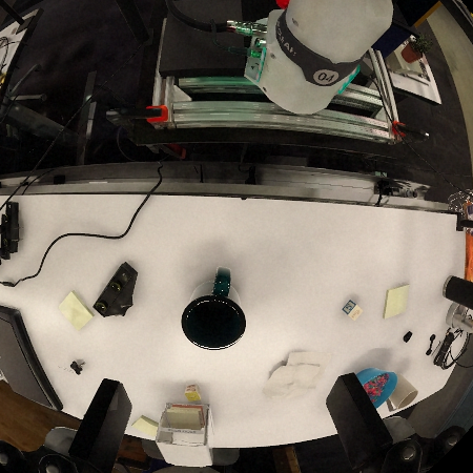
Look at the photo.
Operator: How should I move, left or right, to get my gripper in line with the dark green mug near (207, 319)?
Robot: Left, no doubt.
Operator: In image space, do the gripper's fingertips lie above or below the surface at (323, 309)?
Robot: The gripper's fingertips appear below the surface at (323, 309) in the picture.
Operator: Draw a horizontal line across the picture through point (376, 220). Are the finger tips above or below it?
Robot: The finger tips appear below point (376, 220) in the picture.
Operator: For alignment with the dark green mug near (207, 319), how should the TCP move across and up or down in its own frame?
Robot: Move the gripper 0.025 m to the left and 0.196 m down.
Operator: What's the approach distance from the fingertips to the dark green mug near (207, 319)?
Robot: I'd say 0.293 m.
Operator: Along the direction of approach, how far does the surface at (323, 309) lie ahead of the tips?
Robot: Close to 0.302 m.
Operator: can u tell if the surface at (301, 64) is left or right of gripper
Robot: Right!
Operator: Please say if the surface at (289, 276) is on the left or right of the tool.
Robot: Right, I think.
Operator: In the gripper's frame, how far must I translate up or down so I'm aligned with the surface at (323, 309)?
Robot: The TCP, moving up or down in the gripper's frame to center on the surface at (323, 309), needs to go 0.197 m down.
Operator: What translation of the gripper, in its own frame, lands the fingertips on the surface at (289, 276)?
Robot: Measured from the fingertips in the gripper frame, the surface at (289, 276) lies 0.135 m to the right, 0.119 m down and 0.318 m forward.
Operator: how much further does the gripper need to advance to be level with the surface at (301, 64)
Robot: It's 0.192 m.
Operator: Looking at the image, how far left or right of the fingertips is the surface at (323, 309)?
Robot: It comes to 0.219 m to the right.
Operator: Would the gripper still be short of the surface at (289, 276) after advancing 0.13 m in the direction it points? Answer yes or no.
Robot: Yes.
